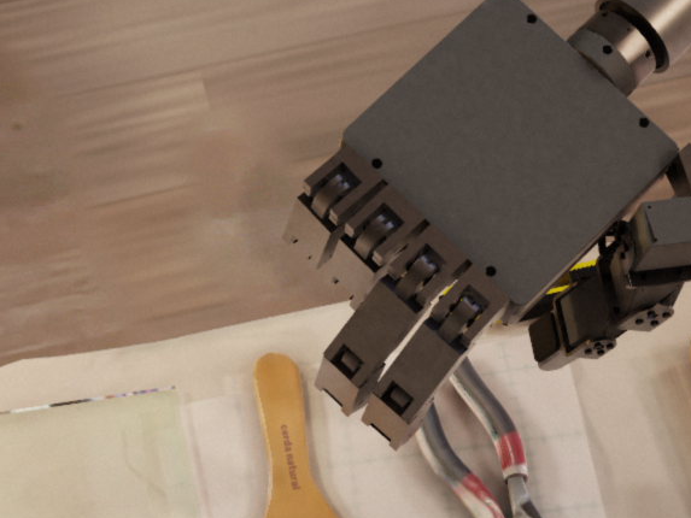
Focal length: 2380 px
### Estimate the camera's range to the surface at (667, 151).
1.17 metres, roughly.

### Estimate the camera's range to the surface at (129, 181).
2.73 metres, roughly.

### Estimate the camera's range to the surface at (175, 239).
2.67 metres, roughly.

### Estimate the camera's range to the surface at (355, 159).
1.15 metres, roughly.

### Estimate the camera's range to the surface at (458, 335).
1.15 metres, roughly.

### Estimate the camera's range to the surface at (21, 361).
1.41 metres, roughly.

